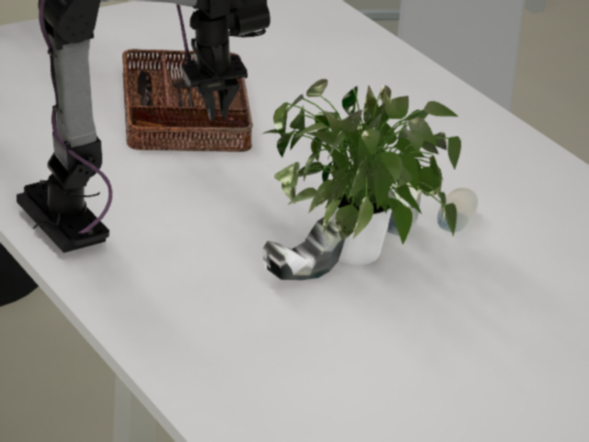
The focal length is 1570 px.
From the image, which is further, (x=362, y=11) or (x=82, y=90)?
(x=362, y=11)

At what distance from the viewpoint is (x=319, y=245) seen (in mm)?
2643

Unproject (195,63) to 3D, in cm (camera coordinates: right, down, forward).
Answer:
(-17.1, -27.2, 271.7)

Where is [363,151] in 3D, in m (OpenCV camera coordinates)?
(0.114, -0.115, 2.599)

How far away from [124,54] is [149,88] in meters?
0.093

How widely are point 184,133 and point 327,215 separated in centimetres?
54.3

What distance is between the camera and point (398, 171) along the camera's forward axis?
2.495 m

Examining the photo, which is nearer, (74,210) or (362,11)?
(74,210)

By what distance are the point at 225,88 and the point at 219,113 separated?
362 millimetres

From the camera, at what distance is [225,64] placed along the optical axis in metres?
2.678

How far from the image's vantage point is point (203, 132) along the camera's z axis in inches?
120.05

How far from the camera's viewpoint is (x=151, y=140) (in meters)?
2.968

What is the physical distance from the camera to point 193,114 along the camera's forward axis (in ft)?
10.001

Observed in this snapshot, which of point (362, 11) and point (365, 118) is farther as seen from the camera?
point (362, 11)

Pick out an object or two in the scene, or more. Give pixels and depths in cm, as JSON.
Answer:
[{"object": "potted plant", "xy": [348, 205], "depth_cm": 258.3}]

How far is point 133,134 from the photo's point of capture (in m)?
2.961

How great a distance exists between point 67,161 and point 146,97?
22.14 inches

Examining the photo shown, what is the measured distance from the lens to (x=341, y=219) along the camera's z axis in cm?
259.2
